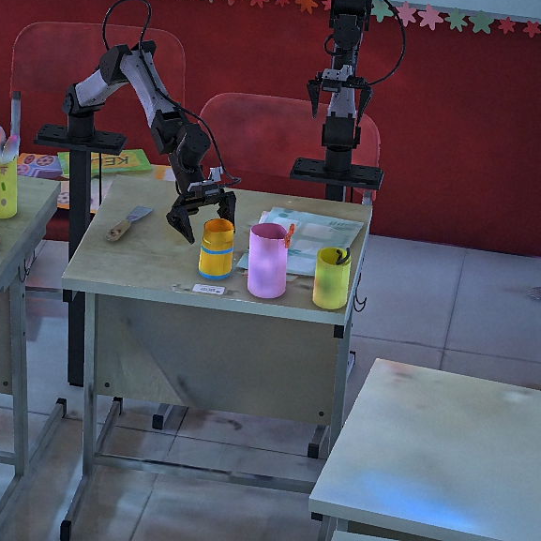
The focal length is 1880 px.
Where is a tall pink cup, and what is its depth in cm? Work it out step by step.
Pixel: (265, 245)
Endpoints: (268, 298), (272, 223)
Size in the image = √((272 - 268)² + (298 - 223)²) = 75 px
Actual size ≈ 15.4 cm
Distance from the camera = focal length · actual size / size in the image = 1880 · 15.4 / 75 = 386.0 cm
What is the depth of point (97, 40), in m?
5.038
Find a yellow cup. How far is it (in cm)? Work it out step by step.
Pixel: (217, 235)
Endpoints: (214, 279), (219, 218)
Size in the image = √((219 - 214)² + (279 - 218)²) = 61 px
Actual size ≈ 12.7 cm
Distance from the camera = focal length · actual size / size in the image = 1880 · 12.7 / 61 = 391.4 cm
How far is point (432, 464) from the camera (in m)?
3.395
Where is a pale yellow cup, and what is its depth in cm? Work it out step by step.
Pixel: (2, 170)
Endpoints: (1, 218), (4, 132)
Size in the image = √((4 - 1)² + (218 - 132)²) = 86 px
Actual size ≈ 19.8 cm
Distance from the camera = focal length · actual size / size in the image = 1880 · 19.8 / 86 = 432.8 cm
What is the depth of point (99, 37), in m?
5.036
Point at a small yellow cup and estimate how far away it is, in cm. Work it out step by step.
Pixel: (323, 291)
Endpoints: (328, 309), (334, 247)
Size in the image = √((334 - 328)² + (309 - 247)²) = 62 px
Actual size ≈ 12.7 cm
Distance from the camera = focal length · actual size / size in the image = 1880 · 12.7 / 62 = 385.1 cm
